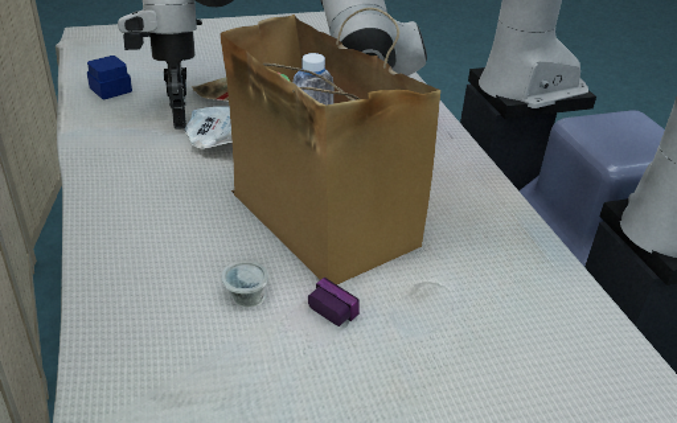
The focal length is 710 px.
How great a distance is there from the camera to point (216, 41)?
162.3 cm

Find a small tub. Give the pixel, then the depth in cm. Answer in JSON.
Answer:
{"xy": [259, 296], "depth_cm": 93.3}

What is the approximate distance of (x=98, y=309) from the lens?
918 millimetres

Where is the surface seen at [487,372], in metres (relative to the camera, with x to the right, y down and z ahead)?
(0.182, 0.197, 0.866)

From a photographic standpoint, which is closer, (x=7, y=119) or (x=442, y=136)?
(x=442, y=136)

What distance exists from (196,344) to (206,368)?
0.042 metres

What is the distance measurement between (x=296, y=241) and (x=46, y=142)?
4.834 feet

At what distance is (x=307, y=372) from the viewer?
852 millimetres

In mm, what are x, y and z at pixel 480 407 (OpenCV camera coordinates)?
(165, 228, 822)

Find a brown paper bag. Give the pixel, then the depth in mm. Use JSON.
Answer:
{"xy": [302, 163], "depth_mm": 916}

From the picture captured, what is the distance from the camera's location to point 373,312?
93.9 cm

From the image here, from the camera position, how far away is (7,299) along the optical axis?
1338 millimetres

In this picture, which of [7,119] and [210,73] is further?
[7,119]

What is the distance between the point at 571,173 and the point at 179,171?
0.710m

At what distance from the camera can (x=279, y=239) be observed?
3.450ft

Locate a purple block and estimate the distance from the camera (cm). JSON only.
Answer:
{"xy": [328, 296], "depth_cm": 91.8}

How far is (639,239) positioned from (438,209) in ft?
0.991

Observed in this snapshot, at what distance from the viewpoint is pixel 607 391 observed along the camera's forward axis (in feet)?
2.788

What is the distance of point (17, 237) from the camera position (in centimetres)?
183.4

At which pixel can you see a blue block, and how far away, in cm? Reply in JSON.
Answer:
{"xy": [109, 70], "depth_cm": 135.0}

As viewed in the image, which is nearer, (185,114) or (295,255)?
(295,255)
